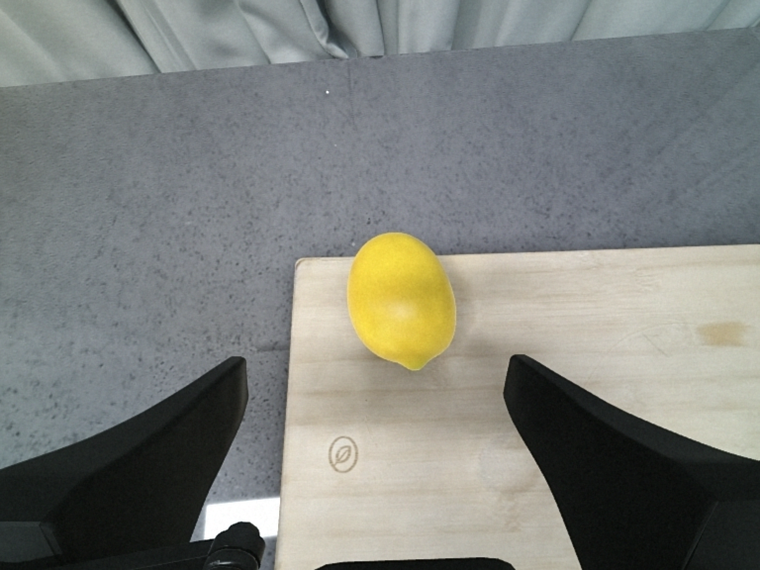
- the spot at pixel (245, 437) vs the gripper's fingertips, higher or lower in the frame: lower
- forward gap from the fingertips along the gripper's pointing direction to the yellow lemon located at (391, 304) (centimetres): 5
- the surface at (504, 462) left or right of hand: right
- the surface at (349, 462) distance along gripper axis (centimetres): 4
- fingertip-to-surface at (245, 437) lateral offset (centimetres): 9 left
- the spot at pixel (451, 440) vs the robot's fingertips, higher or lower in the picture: lower
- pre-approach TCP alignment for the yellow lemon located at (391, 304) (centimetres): 1 right / 1 up
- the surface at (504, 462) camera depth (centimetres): 19
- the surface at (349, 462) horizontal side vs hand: left
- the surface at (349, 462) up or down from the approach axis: down
